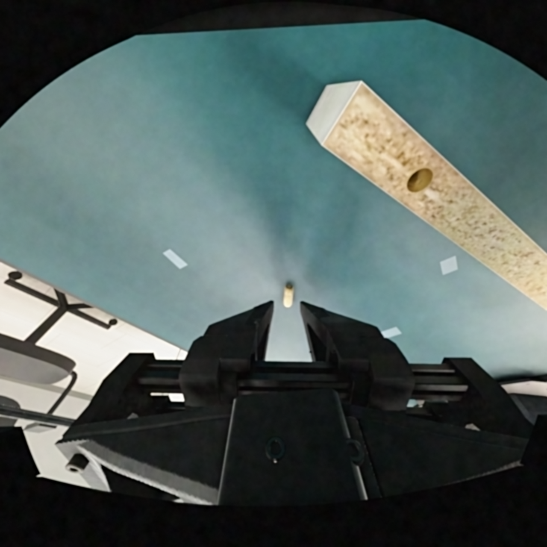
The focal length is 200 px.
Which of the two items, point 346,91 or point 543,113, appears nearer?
point 346,91

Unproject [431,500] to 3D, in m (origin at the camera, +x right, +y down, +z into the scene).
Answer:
(0.009, 0.013, 0.011)

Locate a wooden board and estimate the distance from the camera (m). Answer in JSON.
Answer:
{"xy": [392, 155], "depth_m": 0.062}

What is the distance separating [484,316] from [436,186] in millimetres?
221

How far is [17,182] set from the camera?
0.412ft

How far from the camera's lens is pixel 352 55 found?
0.085m

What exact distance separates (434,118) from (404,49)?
0.109 feet

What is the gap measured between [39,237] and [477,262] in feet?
1.123

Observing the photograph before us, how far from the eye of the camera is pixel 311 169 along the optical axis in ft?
0.377

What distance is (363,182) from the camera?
0.119 metres

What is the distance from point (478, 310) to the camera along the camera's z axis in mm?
196

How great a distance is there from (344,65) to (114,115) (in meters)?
0.113

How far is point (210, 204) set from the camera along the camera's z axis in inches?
5.18

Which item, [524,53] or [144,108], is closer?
[524,53]

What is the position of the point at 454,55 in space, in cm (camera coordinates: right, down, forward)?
(7.7, -9.2, 8.4)

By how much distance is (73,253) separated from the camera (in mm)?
163

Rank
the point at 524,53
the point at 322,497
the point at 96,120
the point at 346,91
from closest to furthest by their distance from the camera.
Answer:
the point at 524,53 < the point at 322,497 < the point at 346,91 < the point at 96,120

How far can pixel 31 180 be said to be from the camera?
125 millimetres
